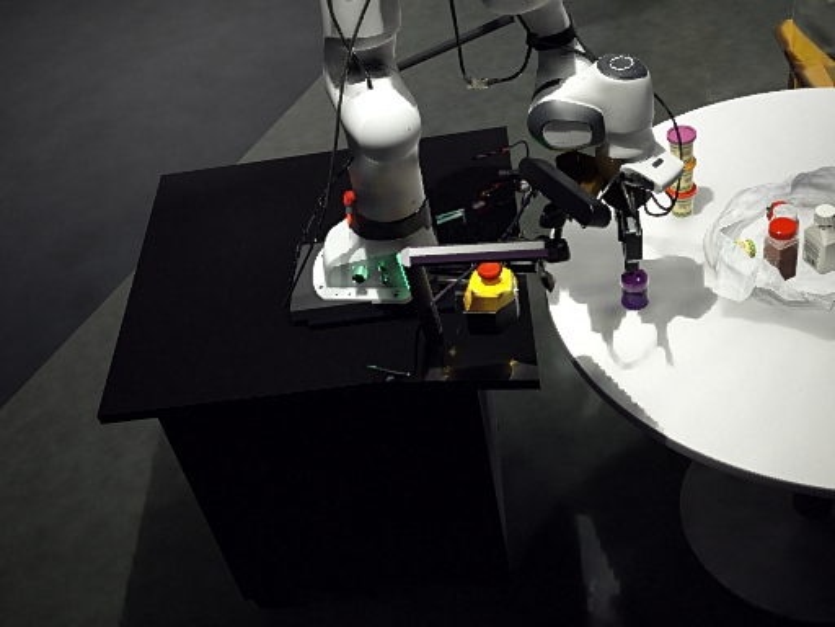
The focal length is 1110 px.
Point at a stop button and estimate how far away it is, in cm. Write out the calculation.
Pixel: (490, 291)
Edges: (463, 298), (518, 298)
Size in pixels = 518 - 463 = 55 px
Real size ≈ 8.6 cm
Distance from the camera = focal length × real size / size in pixels = 1110 × 8.6 / 55 = 173.6 cm
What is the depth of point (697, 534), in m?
2.33
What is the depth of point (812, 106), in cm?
216.5
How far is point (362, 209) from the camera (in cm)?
174.3
